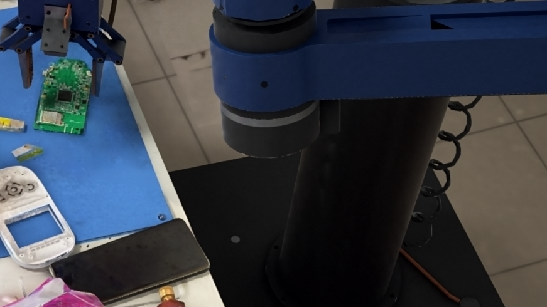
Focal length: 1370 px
Question: Grasp planning: width of the green circuit board at (61,106)? (in m) Format: JSON
Answer: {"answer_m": 0.05}

